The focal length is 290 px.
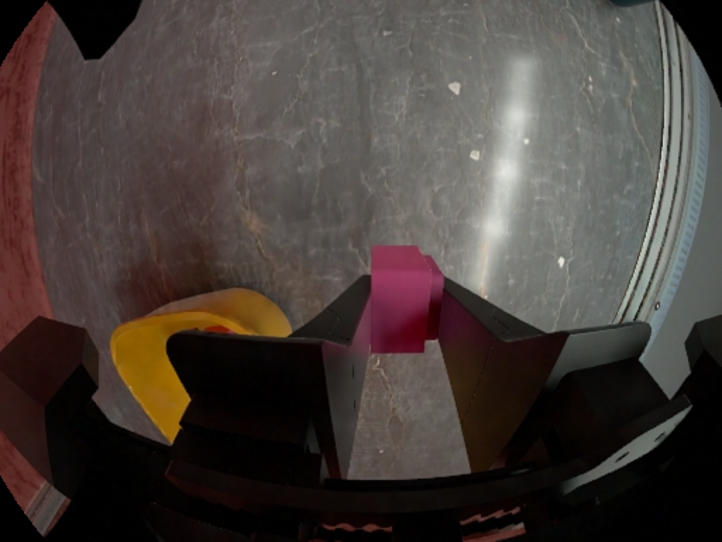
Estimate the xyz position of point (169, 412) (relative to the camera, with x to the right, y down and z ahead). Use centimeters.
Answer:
(-18.4, 13.7, 20.9)

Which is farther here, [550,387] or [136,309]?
[136,309]

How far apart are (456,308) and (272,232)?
149 mm

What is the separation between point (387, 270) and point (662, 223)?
325 mm

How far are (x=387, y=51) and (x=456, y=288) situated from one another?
16.1cm

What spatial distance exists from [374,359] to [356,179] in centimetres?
14.3

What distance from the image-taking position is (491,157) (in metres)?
0.17

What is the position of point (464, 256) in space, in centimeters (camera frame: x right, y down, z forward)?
(7.5, -1.1, 19.7)

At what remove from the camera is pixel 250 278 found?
0.680 feet

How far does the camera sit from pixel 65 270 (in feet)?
0.69

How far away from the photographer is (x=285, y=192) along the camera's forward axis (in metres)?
0.18

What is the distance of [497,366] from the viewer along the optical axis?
0.06 metres

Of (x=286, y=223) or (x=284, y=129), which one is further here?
(x=286, y=223)

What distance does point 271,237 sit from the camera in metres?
0.20

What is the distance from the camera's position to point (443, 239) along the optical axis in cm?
19.3

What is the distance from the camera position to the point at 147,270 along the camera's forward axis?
0.21 m

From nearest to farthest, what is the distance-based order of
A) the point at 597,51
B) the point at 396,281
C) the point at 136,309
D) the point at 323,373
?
1. the point at 323,373
2. the point at 396,281
3. the point at 597,51
4. the point at 136,309
